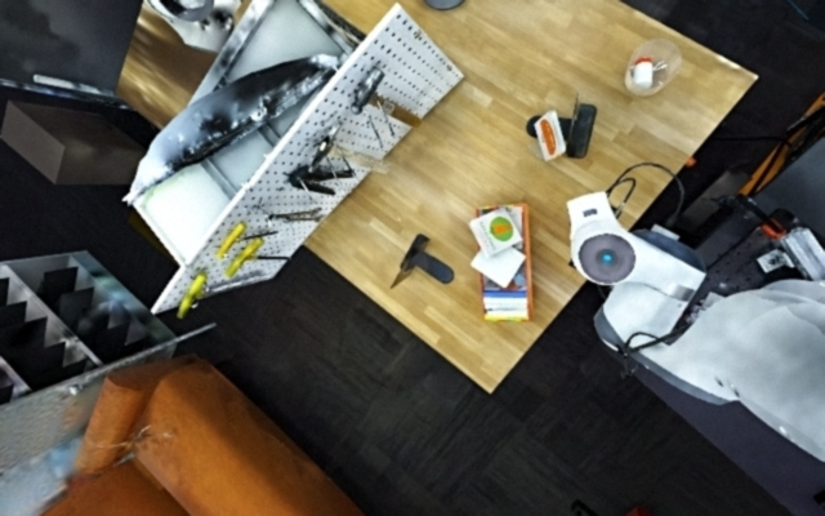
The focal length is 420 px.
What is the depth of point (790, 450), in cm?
89.8
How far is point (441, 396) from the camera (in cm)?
199.1
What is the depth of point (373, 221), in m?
1.16
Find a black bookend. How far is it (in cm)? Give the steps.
Pixel: (576, 138)
Edge pixels: (567, 155), (580, 103)
Span in pixels = √((580 - 567)² + (155 - 103)²) = 54 px
Actual span ≈ 12.0 cm
Depth = focal length · actual span / span in pixels = 420 · 12.0 / 54 = 93.3 cm
